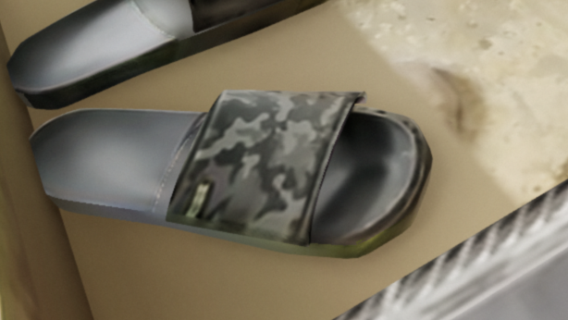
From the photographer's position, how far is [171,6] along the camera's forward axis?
20.39 inches

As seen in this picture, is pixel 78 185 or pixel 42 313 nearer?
pixel 42 313

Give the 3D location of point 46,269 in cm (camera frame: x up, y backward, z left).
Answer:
(-6.4, -35.4, 13.7)

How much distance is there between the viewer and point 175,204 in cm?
39.0

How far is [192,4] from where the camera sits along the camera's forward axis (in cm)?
47.4

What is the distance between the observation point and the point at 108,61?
0.494 meters

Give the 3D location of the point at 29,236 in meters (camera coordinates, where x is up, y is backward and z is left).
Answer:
(-0.044, -0.352, 0.147)

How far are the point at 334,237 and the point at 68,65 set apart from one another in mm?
268

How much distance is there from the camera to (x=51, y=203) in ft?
1.431

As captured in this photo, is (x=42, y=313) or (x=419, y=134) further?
(x=419, y=134)

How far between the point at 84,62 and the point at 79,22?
4.8 centimetres

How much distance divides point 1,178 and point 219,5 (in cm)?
21.5

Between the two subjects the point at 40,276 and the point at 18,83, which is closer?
the point at 40,276

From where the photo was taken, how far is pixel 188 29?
0.501 meters

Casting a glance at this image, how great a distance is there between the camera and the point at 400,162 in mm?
406

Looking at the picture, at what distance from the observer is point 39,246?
36.1 centimetres

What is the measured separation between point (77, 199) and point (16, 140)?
2.32 inches

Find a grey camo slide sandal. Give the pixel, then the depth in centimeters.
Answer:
(133,168), 43.4 centimeters
